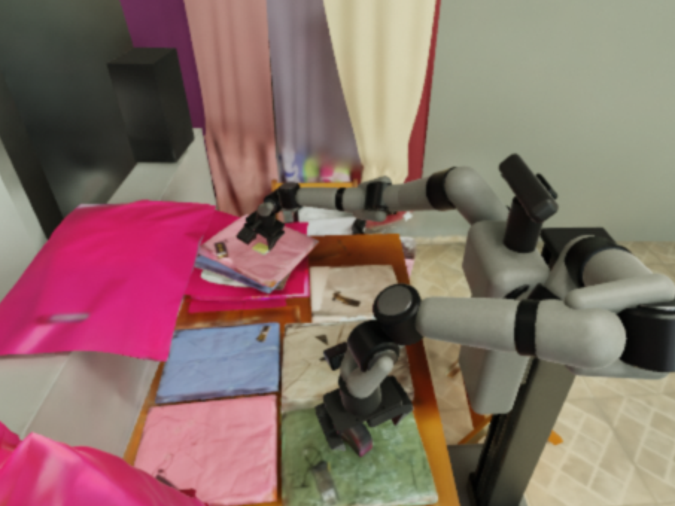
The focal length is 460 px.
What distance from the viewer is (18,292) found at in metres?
0.936

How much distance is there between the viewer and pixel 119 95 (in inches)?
51.66

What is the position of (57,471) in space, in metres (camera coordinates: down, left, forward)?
(0.274, 0.350, 0.608)

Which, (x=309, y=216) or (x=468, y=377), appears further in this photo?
(x=309, y=216)

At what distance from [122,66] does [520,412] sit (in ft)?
4.407

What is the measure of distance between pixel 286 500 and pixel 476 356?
0.473 meters

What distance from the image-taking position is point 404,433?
1.013m

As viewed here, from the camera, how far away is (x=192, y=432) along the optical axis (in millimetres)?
1034

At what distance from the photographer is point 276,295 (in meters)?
1.413

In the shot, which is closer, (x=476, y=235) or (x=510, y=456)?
(x=476, y=235)

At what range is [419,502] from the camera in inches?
35.58

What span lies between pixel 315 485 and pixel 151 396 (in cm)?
46.8

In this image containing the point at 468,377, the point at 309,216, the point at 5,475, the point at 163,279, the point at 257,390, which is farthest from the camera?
the point at 309,216

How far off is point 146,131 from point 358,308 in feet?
2.626

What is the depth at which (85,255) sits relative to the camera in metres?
1.014

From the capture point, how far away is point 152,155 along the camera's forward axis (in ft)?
4.644

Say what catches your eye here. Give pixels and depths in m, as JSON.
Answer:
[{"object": "pink mailer bag", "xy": [204, 290], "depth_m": 1.405}, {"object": "black loudspeaker", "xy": [143, 119], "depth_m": 1.350}, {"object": "large pink bag", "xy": [131, 274], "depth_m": 0.960}]

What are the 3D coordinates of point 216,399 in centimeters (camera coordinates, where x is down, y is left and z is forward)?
(34.9, 28.5, 112.7)
